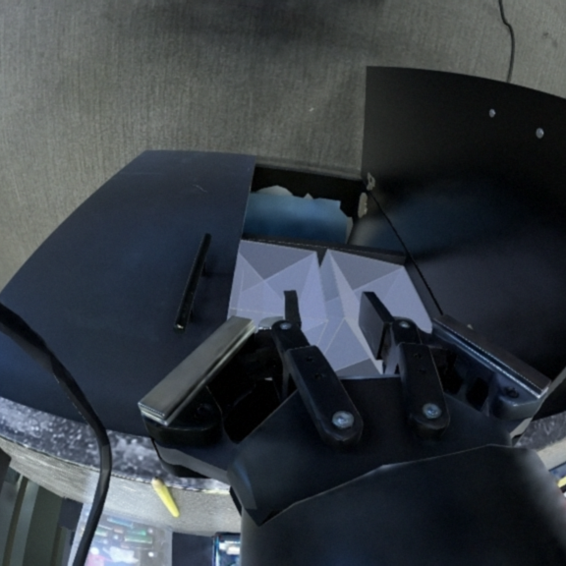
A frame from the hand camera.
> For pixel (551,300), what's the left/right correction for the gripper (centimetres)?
right: 19.9
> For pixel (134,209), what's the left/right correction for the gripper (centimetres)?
left: 27.0
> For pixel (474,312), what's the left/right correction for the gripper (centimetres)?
right: 20.2
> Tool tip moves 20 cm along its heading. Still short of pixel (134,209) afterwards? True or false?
True.
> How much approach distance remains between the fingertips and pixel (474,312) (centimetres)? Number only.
12.2
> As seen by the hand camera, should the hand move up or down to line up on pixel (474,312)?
down
